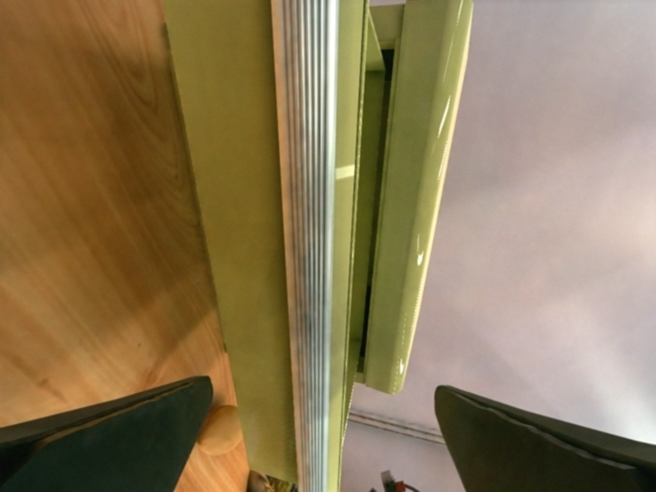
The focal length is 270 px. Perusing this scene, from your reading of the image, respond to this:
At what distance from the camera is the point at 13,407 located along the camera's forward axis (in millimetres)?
120

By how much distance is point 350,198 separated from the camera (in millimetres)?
84

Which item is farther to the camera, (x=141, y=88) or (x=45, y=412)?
(x=141, y=88)

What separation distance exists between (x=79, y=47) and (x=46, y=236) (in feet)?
0.301

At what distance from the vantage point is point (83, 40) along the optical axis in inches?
5.11

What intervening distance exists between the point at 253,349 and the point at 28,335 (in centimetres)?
10.1

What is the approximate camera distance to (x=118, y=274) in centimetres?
16.0

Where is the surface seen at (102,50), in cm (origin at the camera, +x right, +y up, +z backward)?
(-11.6, 10.1, -13.8)

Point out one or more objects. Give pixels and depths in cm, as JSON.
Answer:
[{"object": "green box", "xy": [284, 169], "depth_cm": 7.0}]

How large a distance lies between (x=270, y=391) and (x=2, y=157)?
15.1cm

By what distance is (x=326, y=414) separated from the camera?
10.8cm

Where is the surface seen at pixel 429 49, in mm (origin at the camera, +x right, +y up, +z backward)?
(52, 101, -138)

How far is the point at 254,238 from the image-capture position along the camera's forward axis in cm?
10.1

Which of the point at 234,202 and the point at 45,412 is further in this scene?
the point at 45,412

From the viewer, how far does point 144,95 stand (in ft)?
0.536

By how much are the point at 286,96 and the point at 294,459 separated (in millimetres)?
182

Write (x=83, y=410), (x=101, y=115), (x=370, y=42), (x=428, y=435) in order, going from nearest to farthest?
(x=83, y=410)
(x=370, y=42)
(x=101, y=115)
(x=428, y=435)

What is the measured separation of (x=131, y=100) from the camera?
0.512ft
